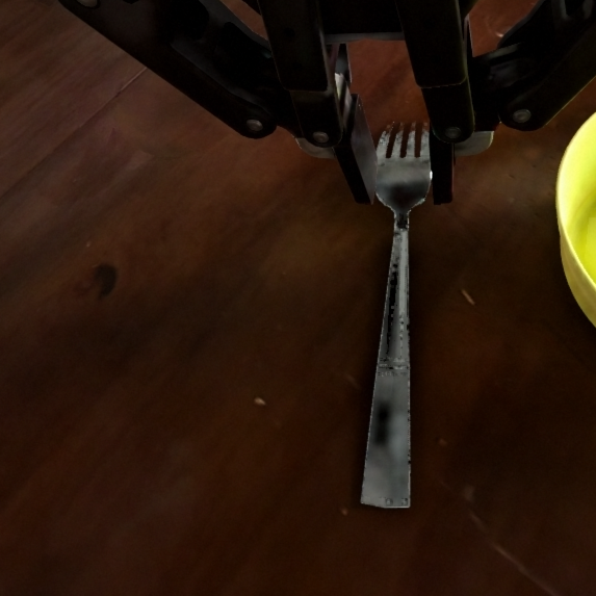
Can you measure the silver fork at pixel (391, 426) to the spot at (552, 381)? 6.6 centimetres.
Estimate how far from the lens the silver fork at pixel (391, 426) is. 17.8 centimetres.
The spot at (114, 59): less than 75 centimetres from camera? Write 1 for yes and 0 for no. 1
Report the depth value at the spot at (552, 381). 16.8 centimetres.
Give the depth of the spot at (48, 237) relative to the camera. 27.3 centimetres.
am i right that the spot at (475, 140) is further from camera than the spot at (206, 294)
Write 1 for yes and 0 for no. 0
